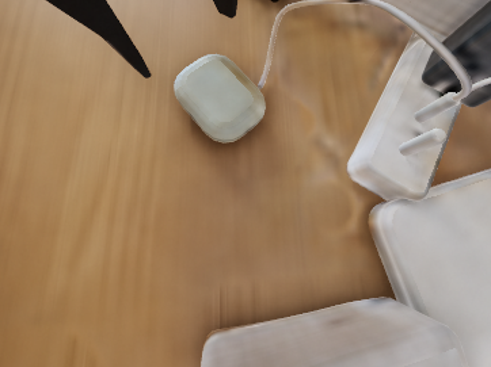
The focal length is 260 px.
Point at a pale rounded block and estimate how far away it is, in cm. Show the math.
Pixel: (219, 106)
Opposite edges: (191, 64), (249, 130)
Size in pixels = sqrt((249 - 191)^2 + (130 - 64)^2) = 88 px
True size ≈ 5.5 cm
Distance = focal length * true size / size in pixels = 260 * 5.5 / 88 = 16.2 cm
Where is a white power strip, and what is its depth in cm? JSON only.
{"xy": [384, 163], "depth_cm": 14.9}
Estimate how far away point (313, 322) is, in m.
0.131
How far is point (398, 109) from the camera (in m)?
0.160
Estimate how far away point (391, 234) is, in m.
0.144
